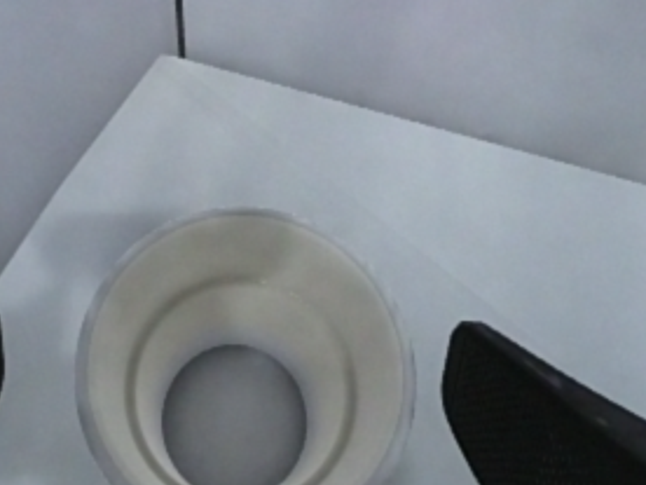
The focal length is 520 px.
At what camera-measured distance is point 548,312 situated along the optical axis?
0.23 meters

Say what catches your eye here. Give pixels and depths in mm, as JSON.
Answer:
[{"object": "cup", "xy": [284, 371], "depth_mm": 187}]

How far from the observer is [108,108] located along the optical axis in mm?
235

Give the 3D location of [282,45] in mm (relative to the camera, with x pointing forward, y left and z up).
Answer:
(271, 23, 107)

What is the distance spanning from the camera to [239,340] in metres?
0.19

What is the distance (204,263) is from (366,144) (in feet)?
0.47

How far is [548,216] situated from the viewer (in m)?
0.26

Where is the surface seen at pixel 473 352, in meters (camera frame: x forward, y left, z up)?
(0.115, -0.029, -0.022)

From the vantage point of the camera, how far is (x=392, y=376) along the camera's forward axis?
0.12 metres

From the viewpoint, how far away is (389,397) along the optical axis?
118 millimetres

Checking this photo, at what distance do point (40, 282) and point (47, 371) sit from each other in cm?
3.7

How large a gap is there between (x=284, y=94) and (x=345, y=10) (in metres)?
0.05

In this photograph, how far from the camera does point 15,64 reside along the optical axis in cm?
15.9

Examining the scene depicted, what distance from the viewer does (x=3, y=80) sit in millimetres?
156
